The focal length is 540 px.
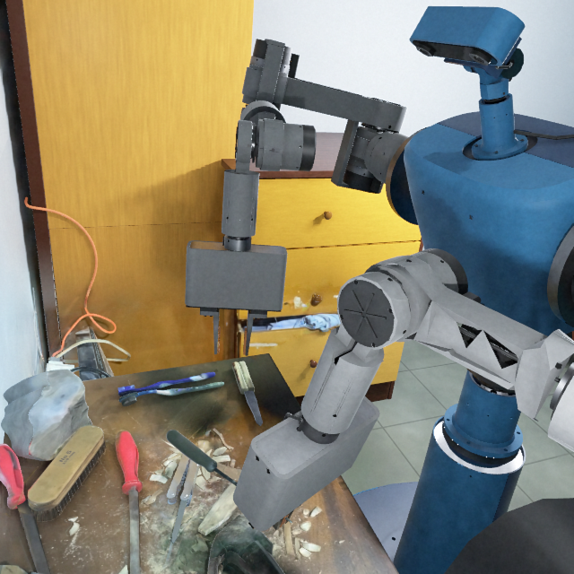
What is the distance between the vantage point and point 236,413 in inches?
35.15

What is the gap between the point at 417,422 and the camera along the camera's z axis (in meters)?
2.031

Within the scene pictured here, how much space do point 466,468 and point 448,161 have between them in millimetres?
522

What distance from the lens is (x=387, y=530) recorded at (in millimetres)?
1240

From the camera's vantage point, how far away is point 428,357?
8.038 ft

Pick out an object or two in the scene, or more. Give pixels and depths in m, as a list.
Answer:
- blue toothbrush (124,399): 0.881 m
- wooden brush (60,483): 0.690 m
- screwdriver (195,457): 0.656 m
- red handled file (10,473): 0.712 m
- grey stone (49,398): 0.776 m

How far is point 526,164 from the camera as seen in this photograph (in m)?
0.641

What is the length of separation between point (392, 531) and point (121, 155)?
1197mm

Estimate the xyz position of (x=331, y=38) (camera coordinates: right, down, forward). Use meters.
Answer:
(0.166, -0.930, 2.027)

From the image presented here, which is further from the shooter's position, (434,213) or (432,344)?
(434,213)

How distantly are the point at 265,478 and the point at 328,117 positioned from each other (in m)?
1.910

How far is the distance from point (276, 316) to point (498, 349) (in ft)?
4.630

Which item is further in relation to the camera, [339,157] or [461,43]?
[339,157]

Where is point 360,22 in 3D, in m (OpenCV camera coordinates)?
(0.278, -0.993, 2.041)

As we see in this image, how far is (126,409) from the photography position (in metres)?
0.878

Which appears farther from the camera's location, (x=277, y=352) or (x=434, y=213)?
(x=277, y=352)

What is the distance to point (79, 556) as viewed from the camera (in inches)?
25.12

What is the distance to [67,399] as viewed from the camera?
77.8cm
